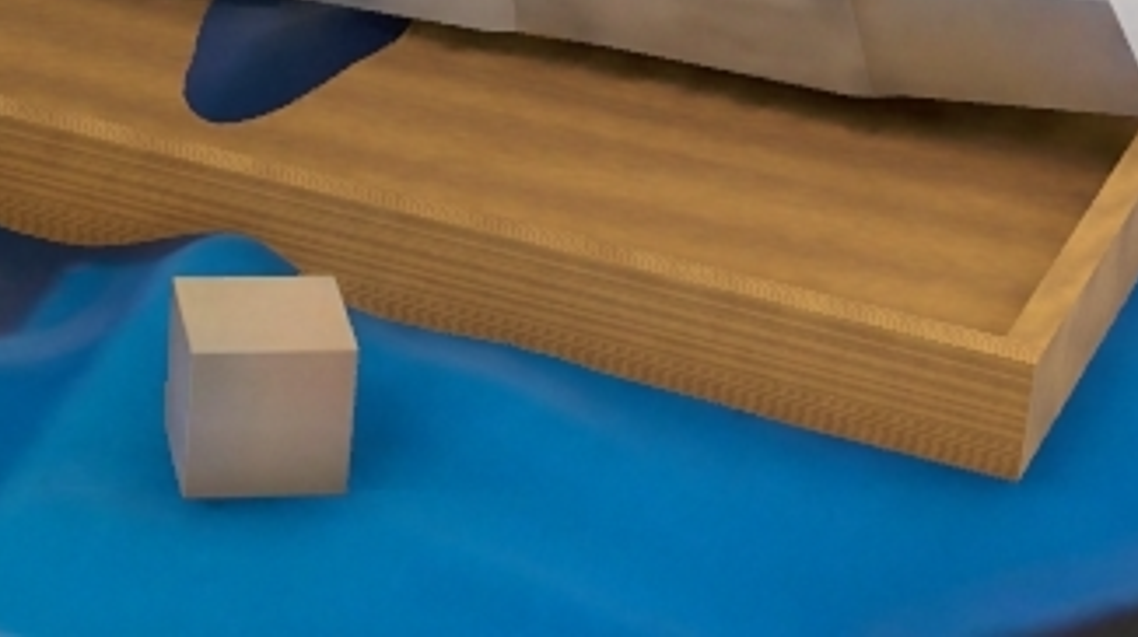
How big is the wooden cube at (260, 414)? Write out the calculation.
True size ~ 4.1 cm
Edge pixels: (260, 277), (260, 496)
Size in the image = 496 - 277 = 219 px
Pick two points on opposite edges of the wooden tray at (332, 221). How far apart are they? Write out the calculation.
True size ~ 1.9 cm
Edge pixels: (321, 269), (343, 178)
Size in the image = sqrt((343 - 321)**2 + (269 - 178)**2) = 94 px
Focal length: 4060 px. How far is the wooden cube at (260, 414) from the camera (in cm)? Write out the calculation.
Distance from the camera = focal length * true size / size in the image = 4060 * 4.1 / 219 = 76.0 cm
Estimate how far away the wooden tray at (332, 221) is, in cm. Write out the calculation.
Distance from the camera = focal length * true size / size in the image = 4060 * 1.9 / 94 = 82.1 cm
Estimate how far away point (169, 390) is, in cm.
74.6
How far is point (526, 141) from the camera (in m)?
0.87
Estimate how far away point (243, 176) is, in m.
0.80
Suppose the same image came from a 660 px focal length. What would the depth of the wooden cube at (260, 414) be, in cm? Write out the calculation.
Distance from the camera = focal length * true size / size in the image = 660 * 4.1 / 219 = 12.4 cm
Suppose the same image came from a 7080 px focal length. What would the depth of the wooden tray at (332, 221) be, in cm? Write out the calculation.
Distance from the camera = focal length * true size / size in the image = 7080 * 1.9 / 94 = 143.1 cm
